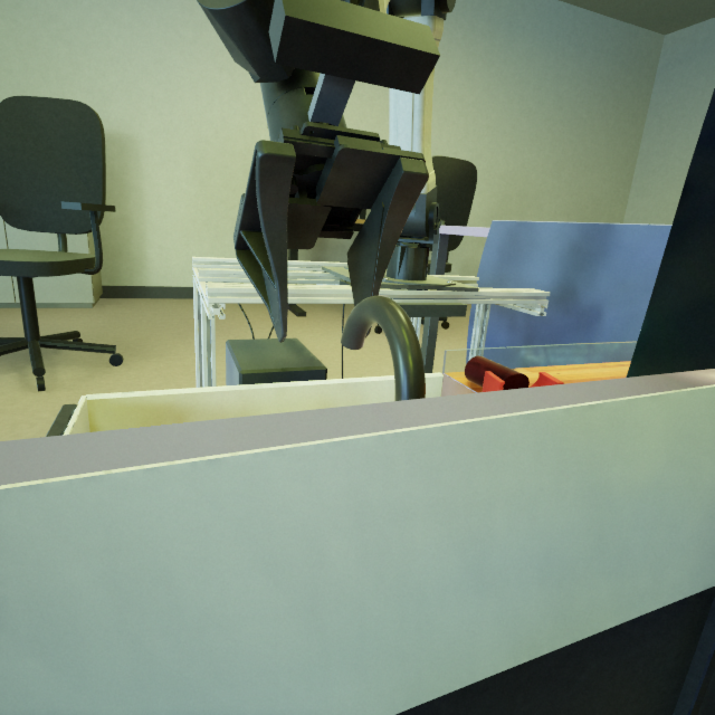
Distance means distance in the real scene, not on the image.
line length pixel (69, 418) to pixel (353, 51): 0.30 m
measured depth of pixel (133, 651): 0.11 m
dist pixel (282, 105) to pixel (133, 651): 0.32 m
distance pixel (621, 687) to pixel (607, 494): 0.15 m
